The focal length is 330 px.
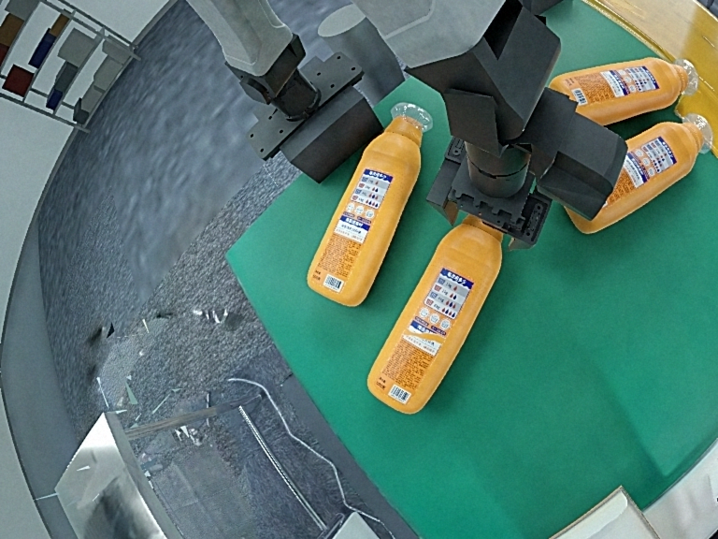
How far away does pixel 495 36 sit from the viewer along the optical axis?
125 mm

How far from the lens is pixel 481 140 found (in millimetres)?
178

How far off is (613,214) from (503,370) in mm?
245

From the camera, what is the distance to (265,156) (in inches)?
17.72

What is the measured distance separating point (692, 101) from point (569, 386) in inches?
21.04

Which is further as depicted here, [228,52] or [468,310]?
[468,310]

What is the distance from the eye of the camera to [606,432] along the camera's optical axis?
1.083ft

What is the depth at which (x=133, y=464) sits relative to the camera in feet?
2.121

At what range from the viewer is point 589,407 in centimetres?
34.6

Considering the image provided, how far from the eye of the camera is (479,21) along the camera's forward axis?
0.360 ft

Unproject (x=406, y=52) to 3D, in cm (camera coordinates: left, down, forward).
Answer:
(-2.4, -11.0, 14.2)

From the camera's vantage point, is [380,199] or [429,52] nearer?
[429,52]

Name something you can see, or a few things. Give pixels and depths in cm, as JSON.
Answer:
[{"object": "orange bottle", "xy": [462, 267], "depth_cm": 37.4}]

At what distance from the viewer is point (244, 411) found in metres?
1.234

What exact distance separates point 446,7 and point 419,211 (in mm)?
366

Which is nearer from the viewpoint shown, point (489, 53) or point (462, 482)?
point (489, 53)

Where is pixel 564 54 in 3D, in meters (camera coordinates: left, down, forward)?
(-0.347, -0.362, 0.401)

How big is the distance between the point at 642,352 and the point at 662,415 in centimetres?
11.0
